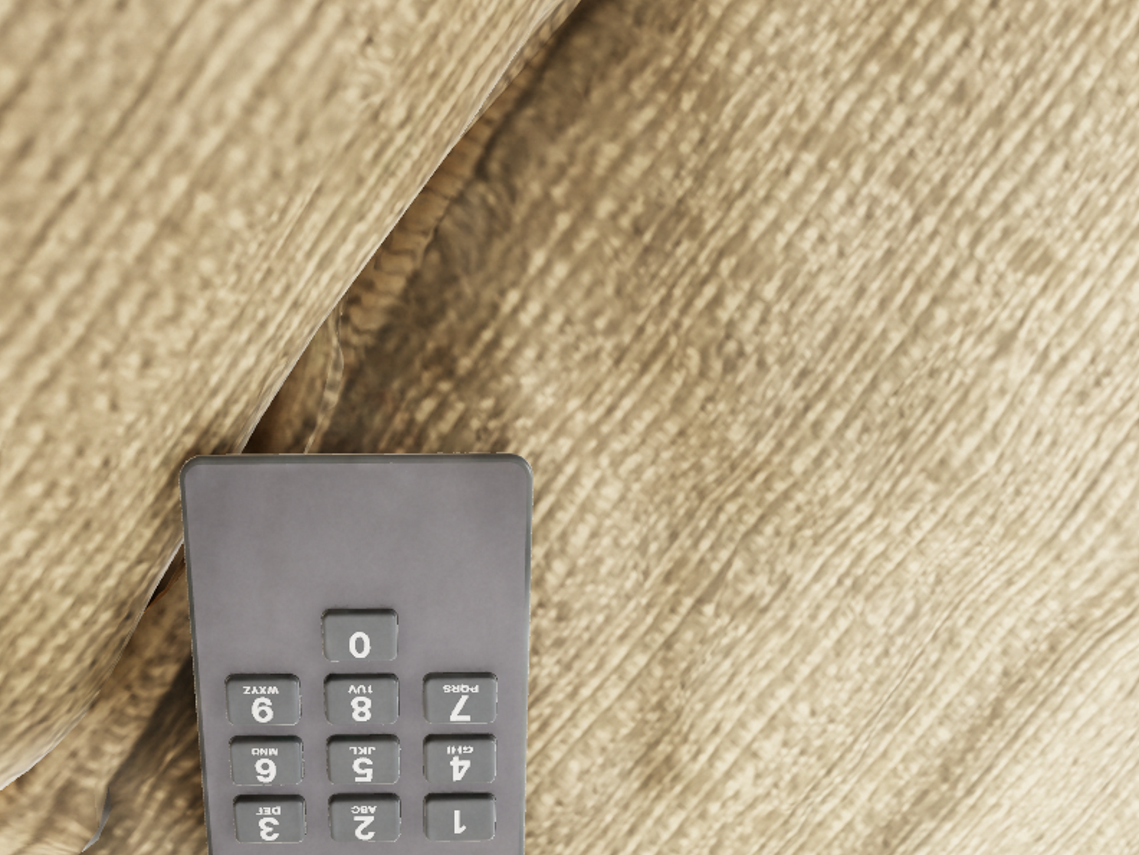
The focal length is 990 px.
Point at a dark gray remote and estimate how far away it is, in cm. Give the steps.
Location: (394, 841)
Opposite edges: (201, 772), (525, 772)
Size in pixels = 525 − 201 = 324 px
True size ≈ 4.5 cm
Distance = focal length × true size / size in pixels = 990 × 4.5 / 324 = 13.8 cm
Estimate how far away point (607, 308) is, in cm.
15.3
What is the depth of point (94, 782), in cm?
15.4
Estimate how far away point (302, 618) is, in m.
0.131
